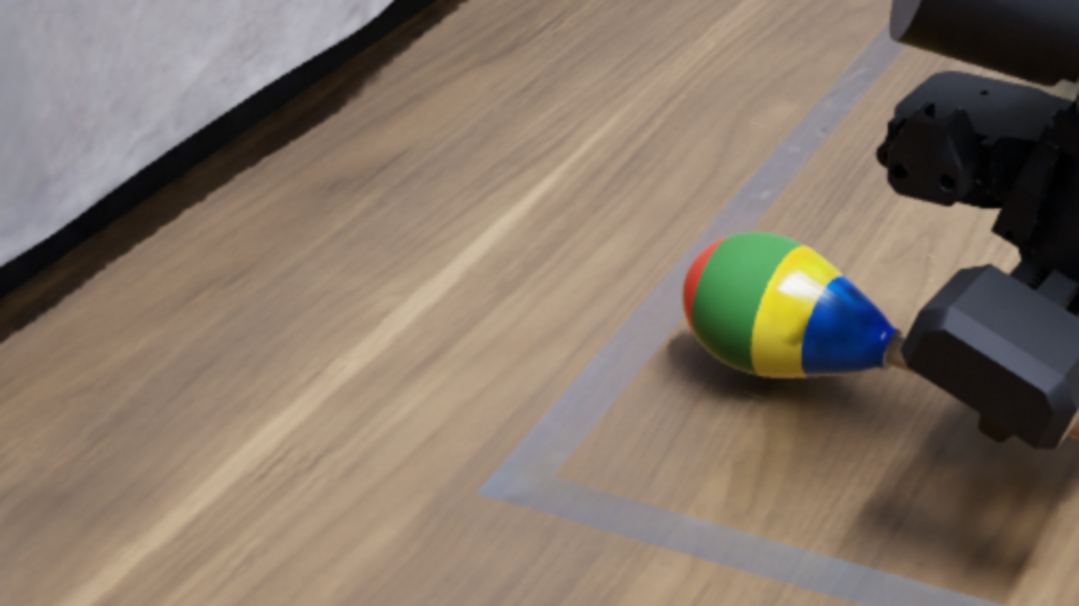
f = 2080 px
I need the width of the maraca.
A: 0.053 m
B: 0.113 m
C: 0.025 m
A
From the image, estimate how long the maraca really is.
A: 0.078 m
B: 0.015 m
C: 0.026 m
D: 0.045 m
A
